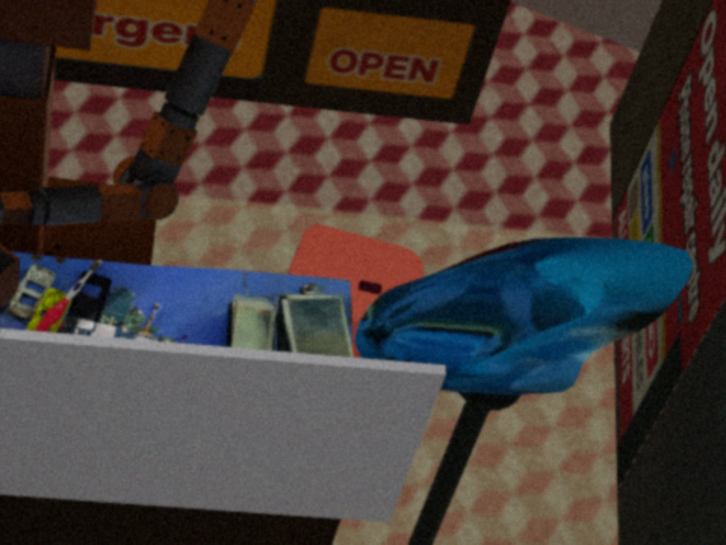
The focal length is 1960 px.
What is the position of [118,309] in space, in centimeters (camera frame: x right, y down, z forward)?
(-40.2, 6.1, 321.5)

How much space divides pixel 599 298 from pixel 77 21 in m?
1.00

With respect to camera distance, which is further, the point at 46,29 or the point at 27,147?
the point at 27,147

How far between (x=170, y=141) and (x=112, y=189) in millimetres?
123

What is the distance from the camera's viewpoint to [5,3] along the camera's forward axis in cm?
301.6

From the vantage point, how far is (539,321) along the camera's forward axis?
3386 mm

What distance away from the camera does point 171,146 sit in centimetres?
302.5

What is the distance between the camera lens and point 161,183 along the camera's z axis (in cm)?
301.0

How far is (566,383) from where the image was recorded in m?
3.21

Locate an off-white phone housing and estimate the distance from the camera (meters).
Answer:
[23,305], 3.183 meters

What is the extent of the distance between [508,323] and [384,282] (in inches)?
14.37

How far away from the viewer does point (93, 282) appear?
323.2 cm

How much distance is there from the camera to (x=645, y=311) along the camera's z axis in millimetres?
3320

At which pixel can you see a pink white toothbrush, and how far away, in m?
(58, 314), 3.170 m

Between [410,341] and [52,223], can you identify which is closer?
[52,223]

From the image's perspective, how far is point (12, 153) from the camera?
10.932 ft

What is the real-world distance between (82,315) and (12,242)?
409 millimetres

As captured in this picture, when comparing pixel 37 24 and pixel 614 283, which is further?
pixel 614 283

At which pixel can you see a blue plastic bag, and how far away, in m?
(489,308), 3.358 m

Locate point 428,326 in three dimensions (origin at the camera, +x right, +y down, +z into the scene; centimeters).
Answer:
(11.1, 9.0, 329.0)

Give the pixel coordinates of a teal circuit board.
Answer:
(114, 308)
